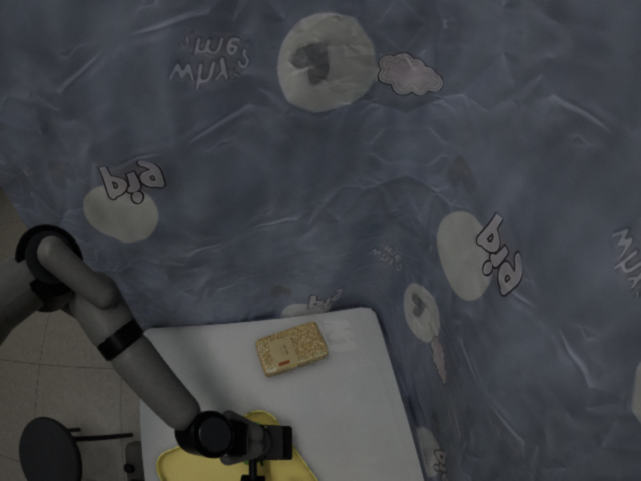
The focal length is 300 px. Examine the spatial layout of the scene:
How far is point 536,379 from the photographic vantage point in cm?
26.0

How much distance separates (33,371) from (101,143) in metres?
1.763

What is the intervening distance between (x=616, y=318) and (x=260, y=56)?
1.503ft

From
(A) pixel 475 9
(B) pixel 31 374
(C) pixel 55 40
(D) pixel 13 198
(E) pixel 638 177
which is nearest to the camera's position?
(E) pixel 638 177

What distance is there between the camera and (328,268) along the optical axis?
0.628 m

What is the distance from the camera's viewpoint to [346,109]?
0.366 meters

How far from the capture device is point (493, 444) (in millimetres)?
314

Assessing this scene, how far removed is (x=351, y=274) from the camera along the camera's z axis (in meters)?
0.696

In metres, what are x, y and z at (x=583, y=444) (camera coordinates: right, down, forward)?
(0.281, 0.218, 0.178)

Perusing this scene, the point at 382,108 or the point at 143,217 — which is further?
the point at 143,217

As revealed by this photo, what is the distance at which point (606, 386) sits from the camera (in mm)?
174

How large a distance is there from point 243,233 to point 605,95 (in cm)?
54.0

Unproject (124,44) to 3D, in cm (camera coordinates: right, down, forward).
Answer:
(-20.0, -20.0, 21.5)

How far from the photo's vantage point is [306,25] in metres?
0.258

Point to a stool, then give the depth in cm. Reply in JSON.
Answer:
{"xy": [46, 439], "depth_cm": 56.6}

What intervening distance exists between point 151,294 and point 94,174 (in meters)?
0.312

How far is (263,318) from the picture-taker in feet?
2.478

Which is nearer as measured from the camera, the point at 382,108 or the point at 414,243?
the point at 382,108
